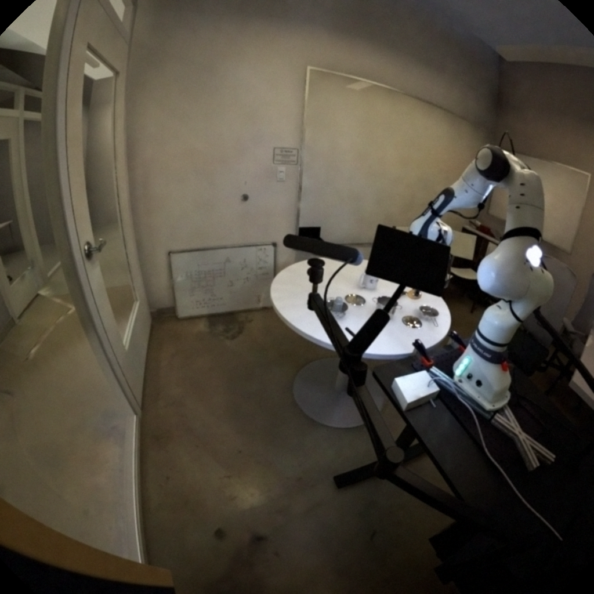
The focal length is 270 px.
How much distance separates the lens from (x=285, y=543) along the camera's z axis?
0.85 metres

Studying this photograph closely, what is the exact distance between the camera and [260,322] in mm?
2286

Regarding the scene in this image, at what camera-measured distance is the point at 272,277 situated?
7.789 feet

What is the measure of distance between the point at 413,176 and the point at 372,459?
8.066 ft

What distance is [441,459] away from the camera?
52.1 centimetres

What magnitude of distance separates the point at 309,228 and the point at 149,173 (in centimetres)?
137.4

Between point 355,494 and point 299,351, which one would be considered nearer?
point 355,494

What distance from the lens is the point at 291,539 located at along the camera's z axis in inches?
34.16

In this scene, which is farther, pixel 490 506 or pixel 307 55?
pixel 307 55

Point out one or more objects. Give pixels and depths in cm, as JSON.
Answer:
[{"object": "door", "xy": [100, 188], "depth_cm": 110.4}, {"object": "white box", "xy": [416, 388], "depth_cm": 68.3}, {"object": "whiteboard", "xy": [252, 278], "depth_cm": 231.2}]

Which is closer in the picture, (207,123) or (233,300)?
(207,123)

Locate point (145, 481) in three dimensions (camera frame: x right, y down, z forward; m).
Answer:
(-0.769, 0.934, 1.010)

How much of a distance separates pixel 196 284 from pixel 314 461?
1.62 meters

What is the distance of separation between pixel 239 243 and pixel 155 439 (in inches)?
61.95

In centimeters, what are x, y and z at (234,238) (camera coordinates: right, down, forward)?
(-50.6, -47.3, 211.8)

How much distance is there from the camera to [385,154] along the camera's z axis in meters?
2.15

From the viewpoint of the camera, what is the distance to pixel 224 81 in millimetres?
1462

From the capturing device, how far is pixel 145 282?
2.02 meters
